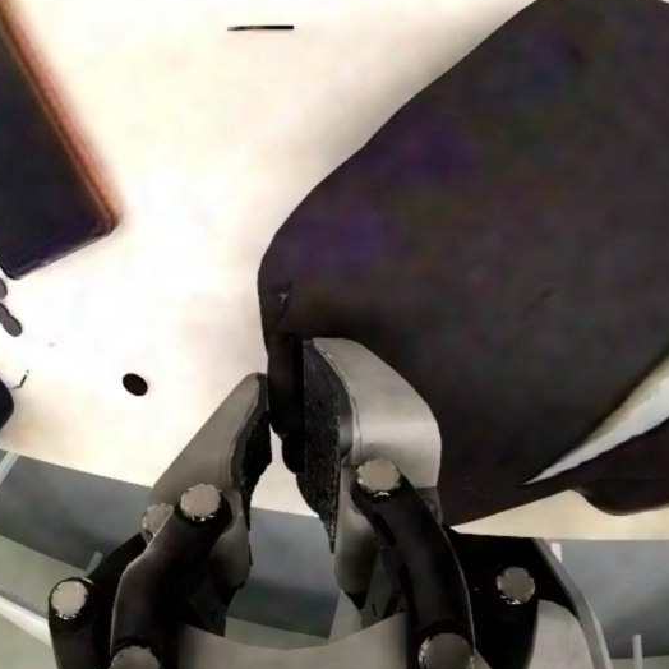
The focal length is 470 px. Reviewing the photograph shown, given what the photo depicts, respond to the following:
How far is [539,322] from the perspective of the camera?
0.13 meters

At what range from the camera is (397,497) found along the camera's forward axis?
74 millimetres

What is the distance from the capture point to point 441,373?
13.6 cm

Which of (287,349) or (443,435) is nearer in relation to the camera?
(287,349)

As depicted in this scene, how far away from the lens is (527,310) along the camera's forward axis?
125 millimetres

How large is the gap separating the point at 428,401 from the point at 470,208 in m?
0.06

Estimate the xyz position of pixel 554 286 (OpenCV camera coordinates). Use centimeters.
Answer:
(6.1, -1.4, 12.0)

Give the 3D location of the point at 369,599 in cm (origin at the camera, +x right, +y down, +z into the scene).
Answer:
(0.8, 5.2, 8.3)

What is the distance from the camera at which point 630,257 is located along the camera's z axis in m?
0.12

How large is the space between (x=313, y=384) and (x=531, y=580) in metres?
0.06

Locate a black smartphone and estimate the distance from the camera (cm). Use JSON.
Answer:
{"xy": [18, 195], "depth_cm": 15.4}

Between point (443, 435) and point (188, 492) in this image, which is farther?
point (443, 435)

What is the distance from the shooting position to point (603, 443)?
170mm

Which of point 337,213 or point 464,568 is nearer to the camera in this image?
point 464,568

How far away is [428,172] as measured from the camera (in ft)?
0.32

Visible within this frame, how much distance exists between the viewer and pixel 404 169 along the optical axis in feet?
0.32

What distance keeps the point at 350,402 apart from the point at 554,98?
80mm
